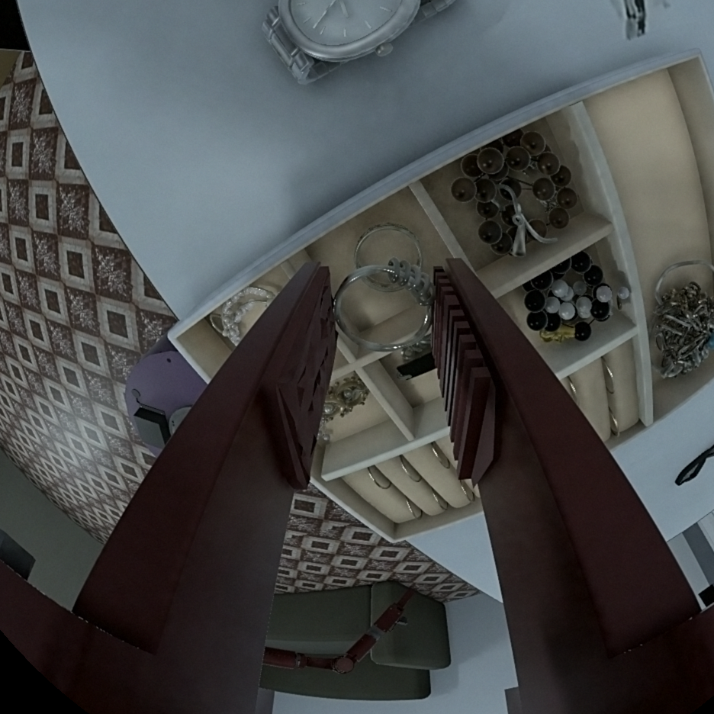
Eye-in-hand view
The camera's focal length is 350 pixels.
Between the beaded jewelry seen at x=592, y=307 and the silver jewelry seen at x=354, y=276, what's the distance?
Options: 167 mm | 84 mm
84 mm
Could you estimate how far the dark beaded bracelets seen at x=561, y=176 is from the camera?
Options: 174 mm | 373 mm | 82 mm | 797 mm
82 mm
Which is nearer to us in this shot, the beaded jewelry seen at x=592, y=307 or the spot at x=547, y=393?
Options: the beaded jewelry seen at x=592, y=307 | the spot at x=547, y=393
the spot at x=547, y=393
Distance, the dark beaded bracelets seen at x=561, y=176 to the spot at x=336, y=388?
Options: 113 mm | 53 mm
113 mm
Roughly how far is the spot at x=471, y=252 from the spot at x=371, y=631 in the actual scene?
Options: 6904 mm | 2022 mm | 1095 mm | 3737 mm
1095 mm
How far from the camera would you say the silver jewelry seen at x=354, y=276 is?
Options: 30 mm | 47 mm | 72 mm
72 mm
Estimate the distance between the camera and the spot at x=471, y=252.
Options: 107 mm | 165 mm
107 mm
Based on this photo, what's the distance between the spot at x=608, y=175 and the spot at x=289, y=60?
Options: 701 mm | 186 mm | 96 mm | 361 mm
96 mm
